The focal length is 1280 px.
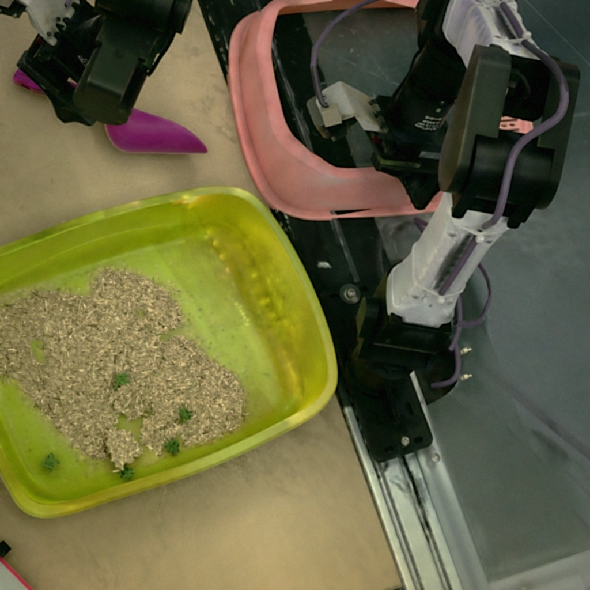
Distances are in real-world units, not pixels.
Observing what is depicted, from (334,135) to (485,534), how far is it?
0.46m

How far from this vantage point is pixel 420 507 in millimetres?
1387

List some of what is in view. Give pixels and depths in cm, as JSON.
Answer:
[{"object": "purple scoop", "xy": [139, 137], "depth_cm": 140.6}]

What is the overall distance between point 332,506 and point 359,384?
0.13 m

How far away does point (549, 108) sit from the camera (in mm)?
1069

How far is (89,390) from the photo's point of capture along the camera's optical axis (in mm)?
1336

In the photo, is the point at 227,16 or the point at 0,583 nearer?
the point at 0,583

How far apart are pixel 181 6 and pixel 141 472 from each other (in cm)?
47.3

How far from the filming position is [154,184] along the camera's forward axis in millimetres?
1442

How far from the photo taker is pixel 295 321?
1375mm

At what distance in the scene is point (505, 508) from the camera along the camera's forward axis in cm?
139.7

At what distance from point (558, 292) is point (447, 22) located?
16.11 inches

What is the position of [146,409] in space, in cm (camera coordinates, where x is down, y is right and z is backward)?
(12.0, -15.6, -134.3)

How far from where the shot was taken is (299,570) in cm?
132.8

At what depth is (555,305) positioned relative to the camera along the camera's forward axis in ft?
4.92

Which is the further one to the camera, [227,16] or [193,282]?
[227,16]

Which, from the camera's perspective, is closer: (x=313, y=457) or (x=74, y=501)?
(x=74, y=501)

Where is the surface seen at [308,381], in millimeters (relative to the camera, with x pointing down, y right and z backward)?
(92, 14, -1369)
